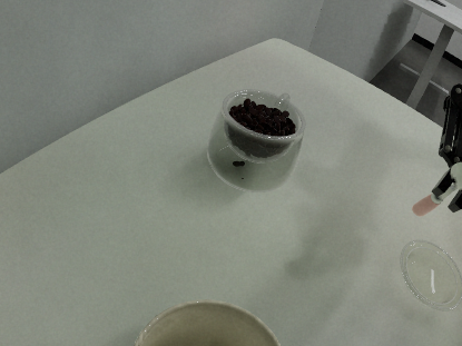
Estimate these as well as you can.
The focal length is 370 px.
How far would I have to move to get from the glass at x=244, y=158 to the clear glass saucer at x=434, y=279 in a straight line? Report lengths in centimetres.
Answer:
26.0cm
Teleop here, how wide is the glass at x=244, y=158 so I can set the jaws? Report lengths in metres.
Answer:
0.098m
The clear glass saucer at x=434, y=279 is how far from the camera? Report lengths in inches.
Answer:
14.2in
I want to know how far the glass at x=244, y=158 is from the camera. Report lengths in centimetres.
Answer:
36.7cm
